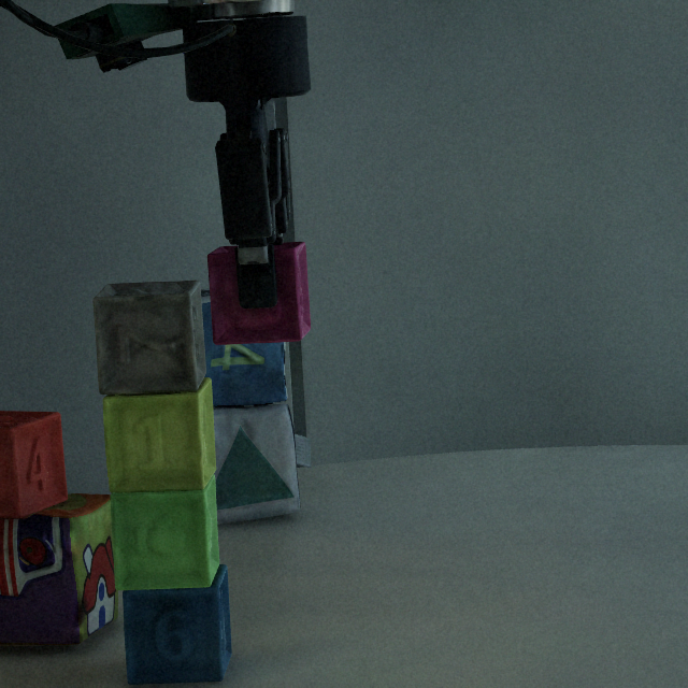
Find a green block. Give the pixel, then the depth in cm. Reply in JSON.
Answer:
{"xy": [147, 542], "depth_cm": 145.6}

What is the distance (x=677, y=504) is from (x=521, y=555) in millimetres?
180

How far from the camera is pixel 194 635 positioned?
146.4 cm

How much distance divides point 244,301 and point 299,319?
0.034 m

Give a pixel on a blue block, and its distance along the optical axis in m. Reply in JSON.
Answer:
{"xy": [197, 650], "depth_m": 1.465}

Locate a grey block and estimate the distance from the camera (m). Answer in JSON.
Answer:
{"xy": [151, 343], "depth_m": 1.444}

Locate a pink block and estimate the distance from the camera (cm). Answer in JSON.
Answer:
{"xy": [285, 323], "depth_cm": 156.3}

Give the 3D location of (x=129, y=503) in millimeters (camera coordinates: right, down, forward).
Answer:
(-119, 89, 1453)

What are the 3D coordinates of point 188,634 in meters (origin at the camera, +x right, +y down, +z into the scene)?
(-0.087, 0.163, 1.462)

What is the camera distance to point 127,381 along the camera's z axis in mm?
1449

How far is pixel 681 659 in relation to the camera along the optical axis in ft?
4.797

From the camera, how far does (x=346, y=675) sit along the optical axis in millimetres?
1464

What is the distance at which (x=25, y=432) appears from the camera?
1550mm

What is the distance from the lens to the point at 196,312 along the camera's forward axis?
1476mm

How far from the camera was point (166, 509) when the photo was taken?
1.453 m

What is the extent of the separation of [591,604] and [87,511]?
312 mm

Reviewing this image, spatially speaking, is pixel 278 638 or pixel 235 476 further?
pixel 235 476

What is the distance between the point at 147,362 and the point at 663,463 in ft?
2.220

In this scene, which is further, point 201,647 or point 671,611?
point 671,611

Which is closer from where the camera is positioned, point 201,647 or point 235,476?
point 201,647

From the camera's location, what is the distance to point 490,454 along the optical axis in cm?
209.2
